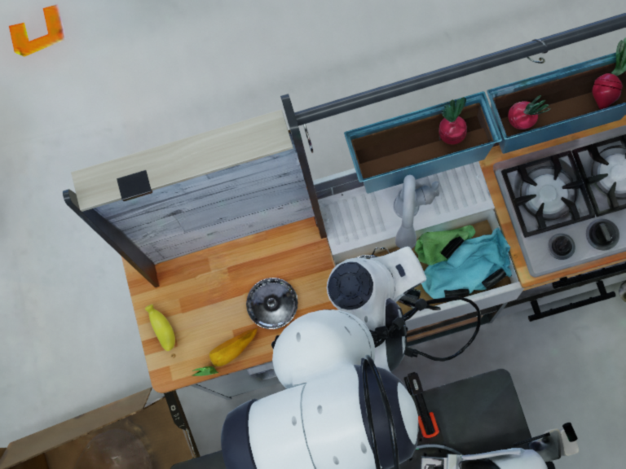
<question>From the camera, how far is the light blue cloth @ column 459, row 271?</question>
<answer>about 1.79 m</answer>
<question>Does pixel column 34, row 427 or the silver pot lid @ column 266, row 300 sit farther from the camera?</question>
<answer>pixel column 34, row 427</answer>
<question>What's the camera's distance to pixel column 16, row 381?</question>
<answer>about 2.33 m</answer>
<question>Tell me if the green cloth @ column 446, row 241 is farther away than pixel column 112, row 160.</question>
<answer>yes</answer>
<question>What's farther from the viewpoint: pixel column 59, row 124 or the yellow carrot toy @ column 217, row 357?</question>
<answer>pixel column 59, row 124</answer>
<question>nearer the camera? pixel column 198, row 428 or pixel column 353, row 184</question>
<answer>pixel column 353, row 184</answer>
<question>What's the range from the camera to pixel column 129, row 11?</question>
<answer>about 2.56 m</answer>
